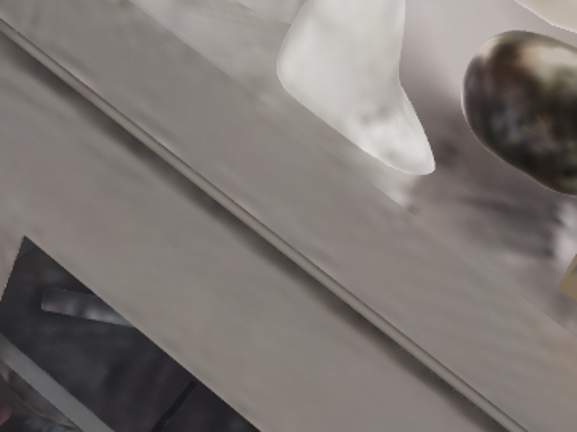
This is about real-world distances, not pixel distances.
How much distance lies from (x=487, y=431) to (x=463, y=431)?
1.0 cm

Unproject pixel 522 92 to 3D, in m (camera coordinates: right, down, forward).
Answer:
(0.092, -0.049, 0.409)

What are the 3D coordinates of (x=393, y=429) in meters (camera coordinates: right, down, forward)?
(0.045, 0.093, 0.438)

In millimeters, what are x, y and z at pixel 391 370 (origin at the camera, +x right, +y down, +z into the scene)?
(43, 65, 424)

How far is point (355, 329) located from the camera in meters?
0.424

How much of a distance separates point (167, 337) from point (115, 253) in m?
0.048

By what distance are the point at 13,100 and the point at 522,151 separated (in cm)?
22.9

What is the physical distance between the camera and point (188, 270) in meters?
0.456

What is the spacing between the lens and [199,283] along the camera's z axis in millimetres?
456

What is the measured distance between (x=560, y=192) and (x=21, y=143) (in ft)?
0.804

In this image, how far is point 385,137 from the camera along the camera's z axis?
38.7cm

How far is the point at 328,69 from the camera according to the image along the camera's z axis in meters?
0.385

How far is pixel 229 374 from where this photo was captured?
1.550ft

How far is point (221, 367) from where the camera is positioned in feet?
1.553

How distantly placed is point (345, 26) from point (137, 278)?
0.169 m

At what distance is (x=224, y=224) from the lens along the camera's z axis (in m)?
0.433

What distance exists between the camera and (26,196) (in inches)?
19.18

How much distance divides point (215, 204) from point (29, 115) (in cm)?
10.3
